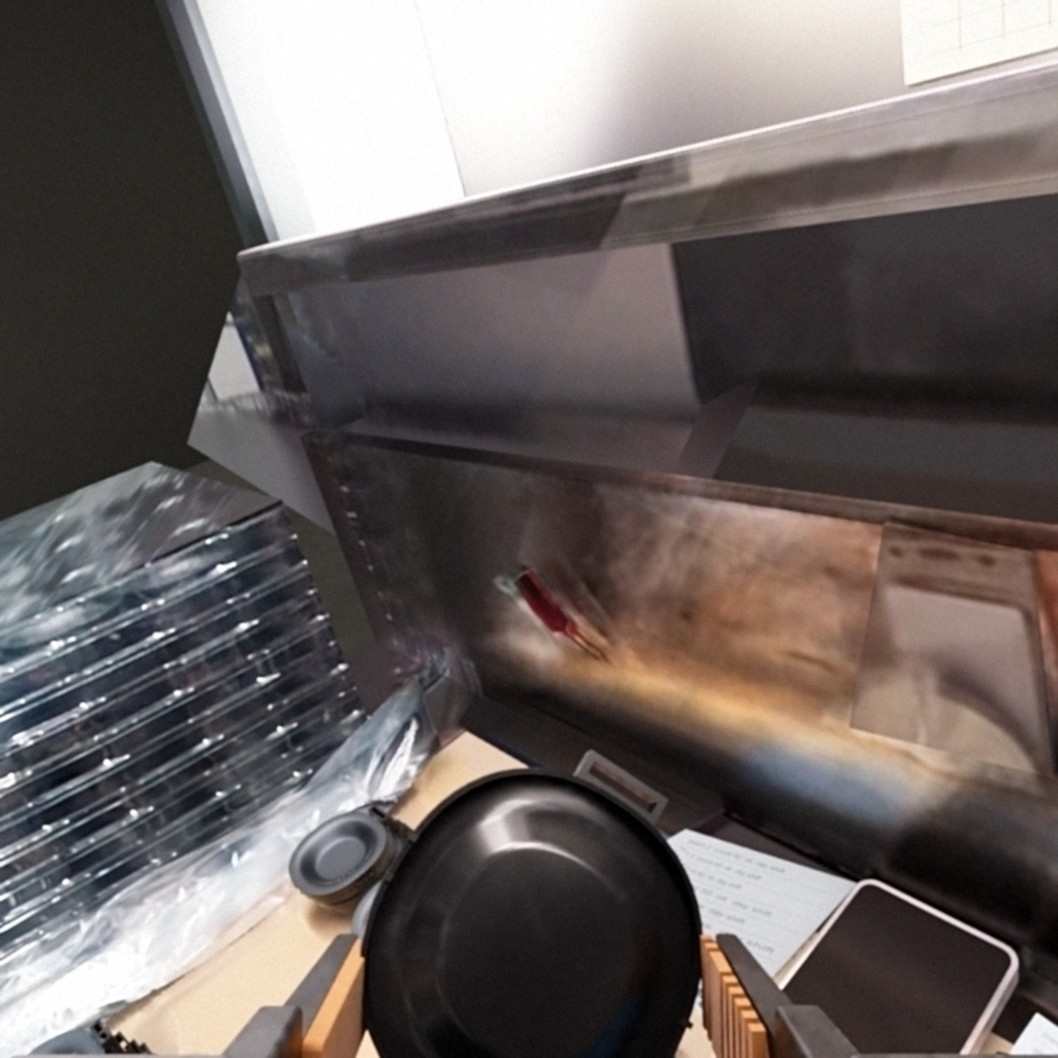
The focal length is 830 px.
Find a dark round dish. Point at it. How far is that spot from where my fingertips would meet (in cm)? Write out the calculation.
Where the fingertips would meet: pixel (536, 977), depth ~ 15.5 cm
Dark round dish: pixel (514, 870), depth ~ 15.1 cm
Forward = object depth - fingertip depth = 15.1 - 15.5 = -0.4 cm
Right of the fingertips ~ -0.4 cm
Down from the fingertips ~ -2.2 cm
Total distance = sqrt(forward**2 + right**2 + down**2) = sqrt((-0.4)**2 + (-0.4)**2 + (-2.2)**2) = 2.3 cm
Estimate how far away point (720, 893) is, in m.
0.463
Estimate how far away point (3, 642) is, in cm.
46.4
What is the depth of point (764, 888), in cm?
45.9
